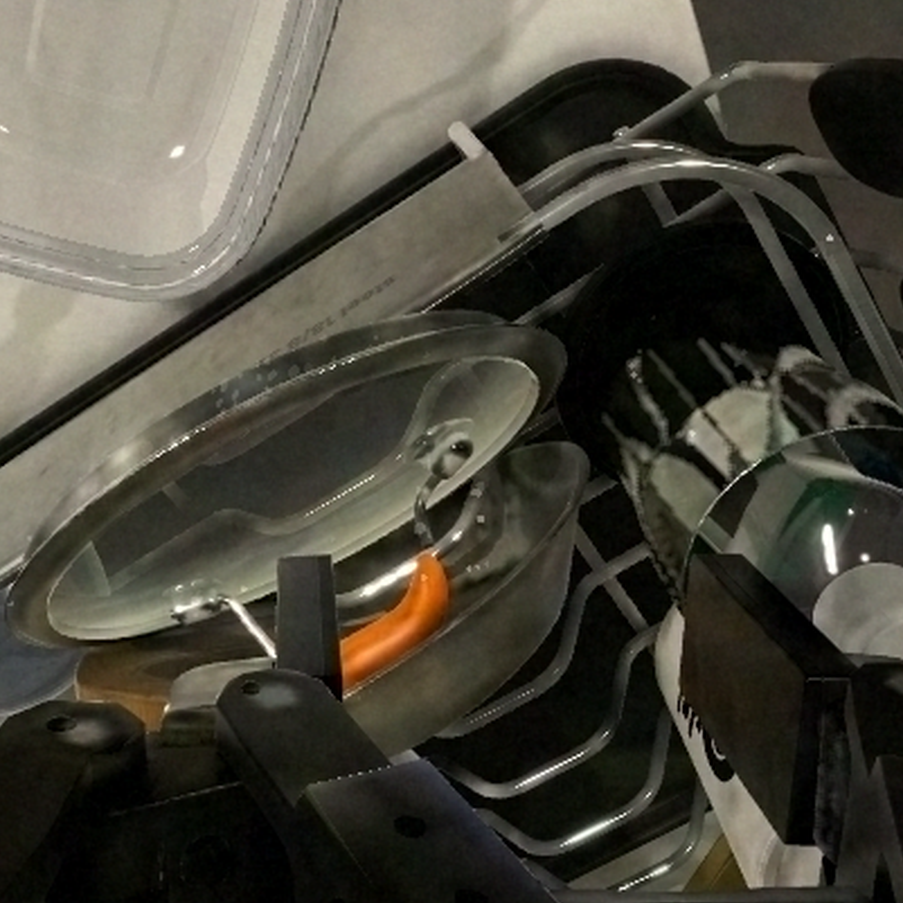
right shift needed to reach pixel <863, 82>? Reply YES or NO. YES
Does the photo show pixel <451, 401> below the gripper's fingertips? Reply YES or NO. NO
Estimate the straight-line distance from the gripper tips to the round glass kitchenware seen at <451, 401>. 10.0 centimeters
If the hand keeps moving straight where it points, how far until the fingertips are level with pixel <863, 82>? 11.2 centimeters
